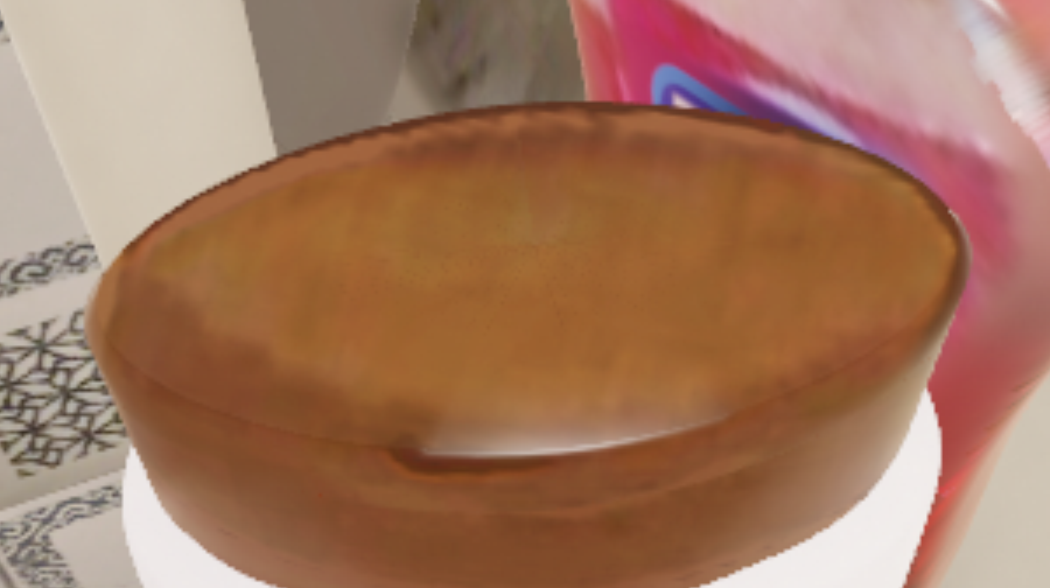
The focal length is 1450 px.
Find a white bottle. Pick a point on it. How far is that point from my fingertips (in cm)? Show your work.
Where the fingertips would meet: pixel (577, 448), depth ≈ 7.6 cm
White bottle: pixel (596, 330), depth ≈ 11.1 cm
Forward = object depth - fingertip depth = 11.1 - 7.6 = 3.5 cm
Right of the fingertips ≈ 0.3 cm
Down from the fingertips ≈ -0.2 cm
Straight-line distance = sqrt(forward^2 + right^2 + down^2) = sqrt(3.5^2 + 0.3^2 + (-0.2)^2) = 3.5 cm
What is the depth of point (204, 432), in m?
0.109
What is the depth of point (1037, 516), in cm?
33.5
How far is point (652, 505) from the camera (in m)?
0.115
